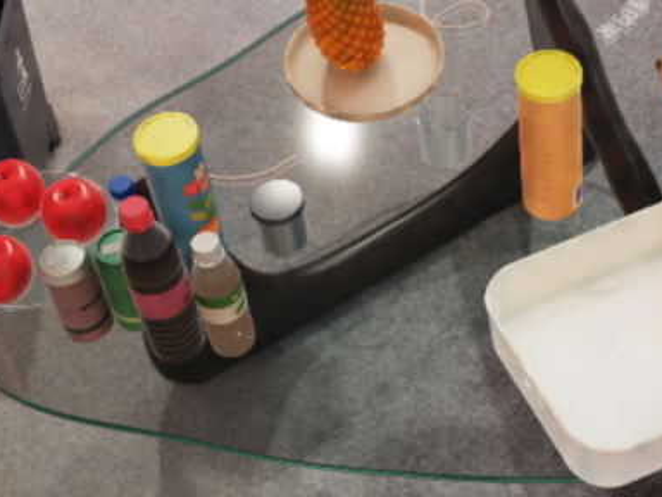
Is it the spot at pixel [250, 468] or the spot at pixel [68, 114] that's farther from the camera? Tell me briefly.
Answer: It would be the spot at pixel [68, 114].
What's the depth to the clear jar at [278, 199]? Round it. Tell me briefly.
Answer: The clear jar at [278, 199] sits about 1.8 m away.
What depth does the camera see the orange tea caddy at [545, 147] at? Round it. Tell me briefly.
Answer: About 1.7 m from the camera.
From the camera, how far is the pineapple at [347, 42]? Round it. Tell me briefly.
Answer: I'd estimate 1.9 m.
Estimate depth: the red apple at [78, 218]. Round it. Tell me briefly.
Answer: Depth: 1.8 m.
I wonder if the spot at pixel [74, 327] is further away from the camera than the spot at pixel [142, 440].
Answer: no
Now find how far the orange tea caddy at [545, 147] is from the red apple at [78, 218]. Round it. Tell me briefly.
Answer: Approximately 0.5 m.
